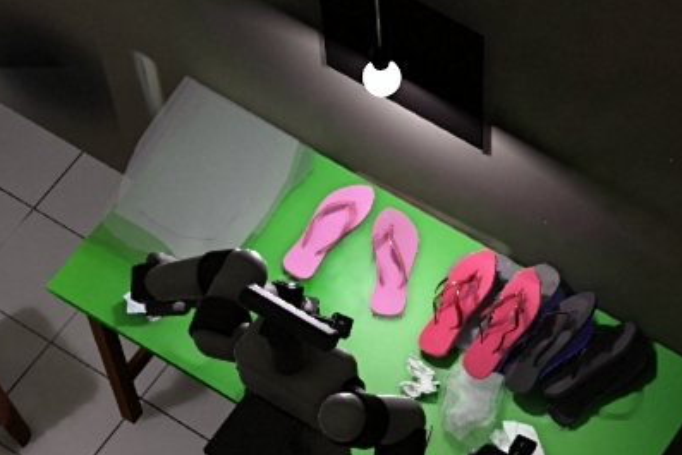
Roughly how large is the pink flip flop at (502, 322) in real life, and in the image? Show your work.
Physical size ≈ 23.5 cm
Endpoints: (465, 369), (539, 277)
Size in the image = √((539 - 465)² + (369 - 277)²) = 118 px
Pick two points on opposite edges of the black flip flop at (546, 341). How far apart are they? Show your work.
Physical size ≈ 25.2 cm
Endpoints: (508, 387), (587, 292)
Size in the image = √((587 - 508)² + (387 - 292)²) = 124 px
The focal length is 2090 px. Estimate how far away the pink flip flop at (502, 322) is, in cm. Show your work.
Distance from the camera = focal length × physical size / size in the image = 2090 × 23.5 / 118 = 416.2 cm
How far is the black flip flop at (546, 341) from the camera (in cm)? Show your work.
Distance from the camera = focal length × physical size / size in the image = 2090 × 25.2 / 124 = 424.7 cm
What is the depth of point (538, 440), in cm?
411.0
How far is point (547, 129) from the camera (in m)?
3.82
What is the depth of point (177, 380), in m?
4.92
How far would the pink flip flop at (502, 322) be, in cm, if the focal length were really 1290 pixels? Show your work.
Distance from the camera = focal length × physical size / size in the image = 1290 × 23.5 / 118 = 256.9 cm
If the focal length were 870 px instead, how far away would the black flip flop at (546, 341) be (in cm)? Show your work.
Distance from the camera = focal length × physical size / size in the image = 870 × 25.2 / 124 = 176.8 cm
